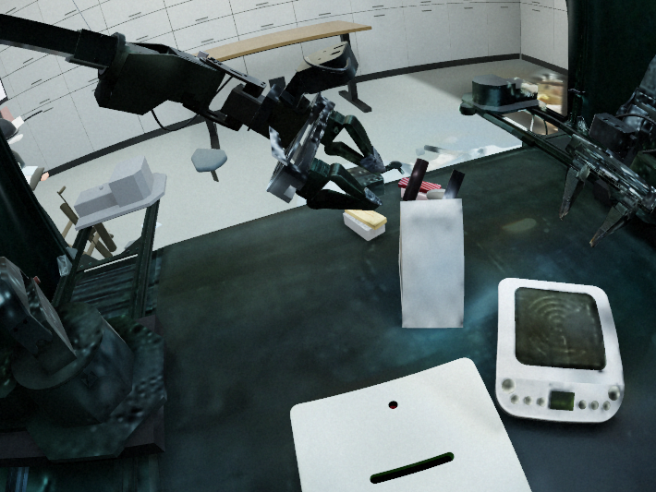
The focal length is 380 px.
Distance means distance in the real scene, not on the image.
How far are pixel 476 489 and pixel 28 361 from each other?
1.388 feet

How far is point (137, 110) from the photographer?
30.5 centimetres

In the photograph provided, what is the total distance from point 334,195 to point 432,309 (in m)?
0.185

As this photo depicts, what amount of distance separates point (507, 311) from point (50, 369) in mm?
492

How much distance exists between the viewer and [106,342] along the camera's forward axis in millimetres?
334

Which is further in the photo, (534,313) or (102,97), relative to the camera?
(534,313)

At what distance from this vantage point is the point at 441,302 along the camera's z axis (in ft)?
1.441

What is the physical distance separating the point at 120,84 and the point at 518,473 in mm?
437

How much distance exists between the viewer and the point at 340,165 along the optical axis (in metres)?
0.352

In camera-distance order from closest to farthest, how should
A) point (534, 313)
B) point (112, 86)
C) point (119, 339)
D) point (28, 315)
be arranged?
point (28, 315), point (112, 86), point (119, 339), point (534, 313)

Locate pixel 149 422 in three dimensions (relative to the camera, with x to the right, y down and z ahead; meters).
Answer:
(-0.178, 0.184, 0.329)

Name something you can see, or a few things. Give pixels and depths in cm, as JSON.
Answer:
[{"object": "white kitchen scale", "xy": [534, 372], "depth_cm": 34.2}, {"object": "holder", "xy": [419, 251], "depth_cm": 43.6}]

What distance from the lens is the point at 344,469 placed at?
0.231 metres

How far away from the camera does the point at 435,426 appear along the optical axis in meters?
0.247

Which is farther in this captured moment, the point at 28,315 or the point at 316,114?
the point at 316,114

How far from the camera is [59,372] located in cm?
28.7

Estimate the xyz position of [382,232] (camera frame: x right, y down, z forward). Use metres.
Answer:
(0.087, -0.022, 0.596)

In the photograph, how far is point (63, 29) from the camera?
0.211m
